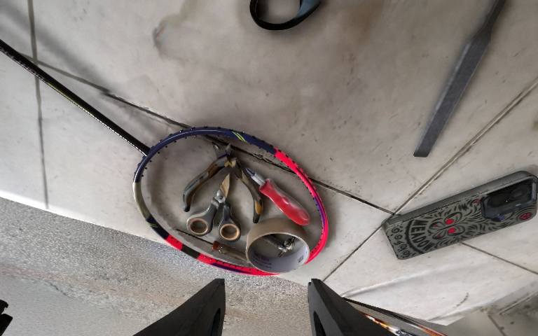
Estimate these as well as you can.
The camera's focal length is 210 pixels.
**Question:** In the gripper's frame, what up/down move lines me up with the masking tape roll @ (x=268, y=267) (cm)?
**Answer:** 12 down

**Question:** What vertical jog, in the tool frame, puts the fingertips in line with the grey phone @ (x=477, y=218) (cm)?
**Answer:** 4 down

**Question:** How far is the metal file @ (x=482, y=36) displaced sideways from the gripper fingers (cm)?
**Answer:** 16 to the right

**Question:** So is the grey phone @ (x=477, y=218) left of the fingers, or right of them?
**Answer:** right

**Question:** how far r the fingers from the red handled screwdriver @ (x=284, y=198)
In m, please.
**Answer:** 0.14

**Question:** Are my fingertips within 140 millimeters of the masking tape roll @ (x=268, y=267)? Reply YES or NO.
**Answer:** NO

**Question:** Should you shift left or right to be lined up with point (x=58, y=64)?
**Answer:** left

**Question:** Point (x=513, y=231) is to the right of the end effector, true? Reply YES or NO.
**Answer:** YES

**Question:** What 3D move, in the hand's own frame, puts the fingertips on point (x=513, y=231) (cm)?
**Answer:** 33 to the right, then 6 down, then 17 forward

